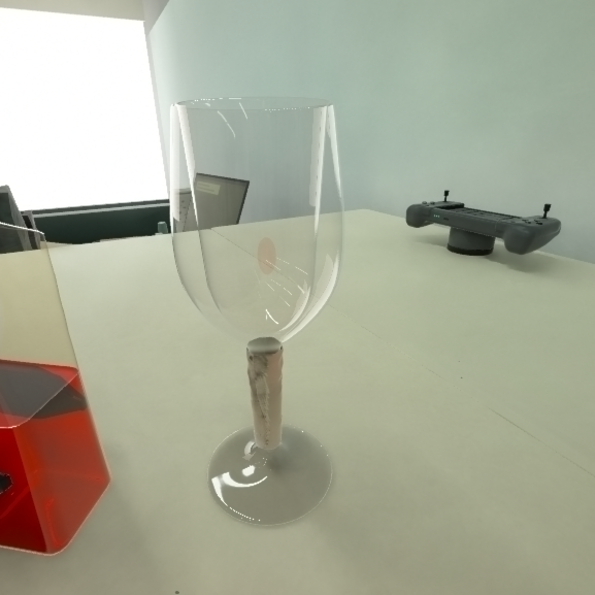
Of the spot at pixel (84, 279) and the dark grey cylinder at pixel (472, 239), the shallower in depth is the spot at pixel (84, 279).
In the real scene, the clear wine glass at pixel (279, 196) and the dark grey cylinder at pixel (472, 239) are separated by 51.8 cm, point to point.
Judging by eye, the clear wine glass at pixel (279, 196) is 11.6 cm from the camera.
Measured from the camera, the dark grey game controller at pixel (453, 216) is 56.9 cm away.
The depth of the spot at pixel (457, 430) is 23.2 cm.
In the real scene, the spot at pixel (136, 320) and the dark grey game controller at pixel (453, 216) are separated by 46.2 cm, point to point.
